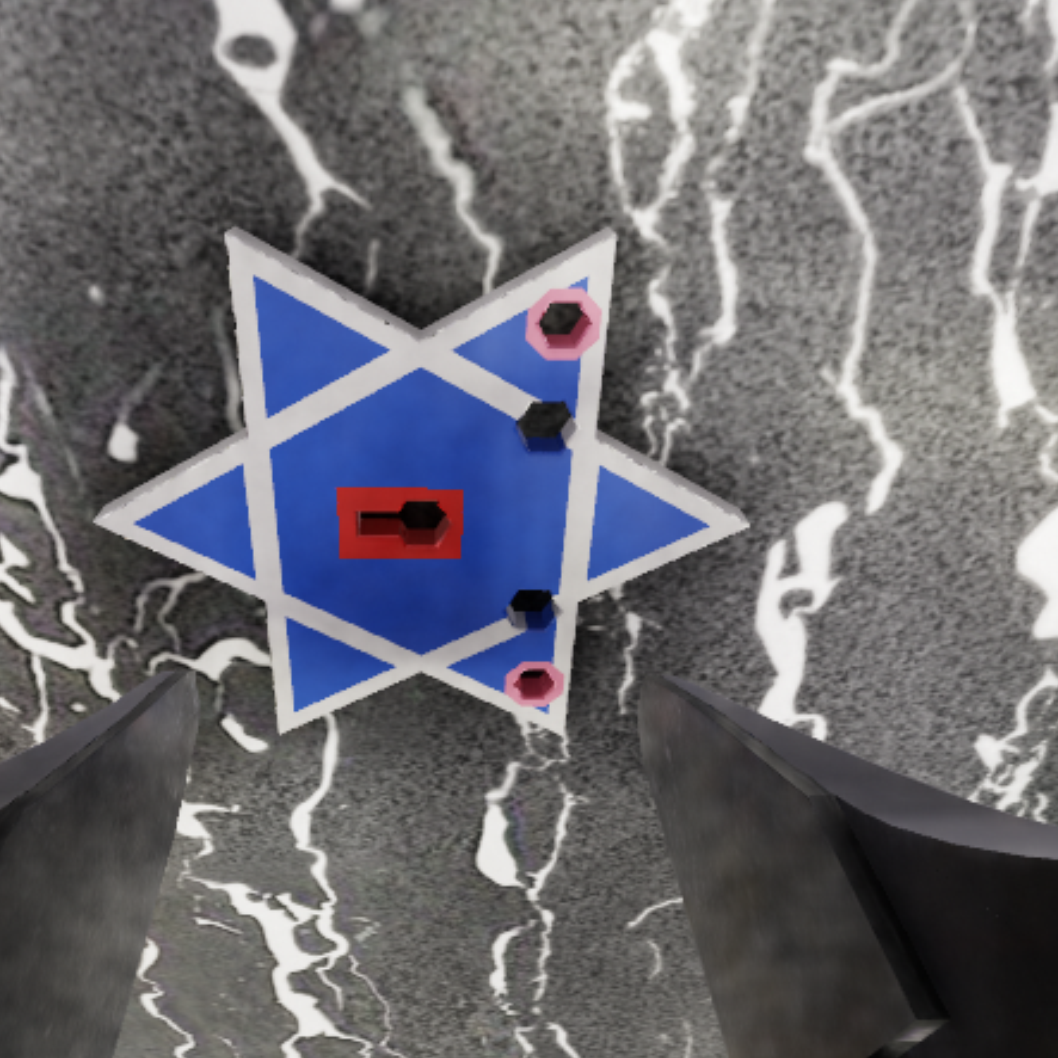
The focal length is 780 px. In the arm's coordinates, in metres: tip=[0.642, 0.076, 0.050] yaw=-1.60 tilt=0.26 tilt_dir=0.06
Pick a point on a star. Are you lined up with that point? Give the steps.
Star: at (318, 431)
Going straight down, the gripper lands at: (408, 638)
Offset right in the picture: about -0.013 m
Offset up in the picture: about 0.042 m
Picture right, in the arm's axes = (cos(yaw), sin(yaw)) = (cos(-1.60), sin(-1.60)) = (-0.029, -1.000)
Picture up, in the arm's axes = (-sin(yaw), cos(yaw)) = (1.000, -0.029)
Move = offset right * picture right + offset up * picture up = -0.013 * (-0.029, -1.000) + 0.042 * (1.000, -0.029) = (0.042, 0.012) m
Goal = tip + move = (0.642, 0.076) + (0.042, 0.012) = (0.684, 0.088) m
Length of the move = sqrt(0.042^2 + 0.012^2) = 0.044 m
Lined up (within 0.02 m)? 0.044 >= 0.02, so no
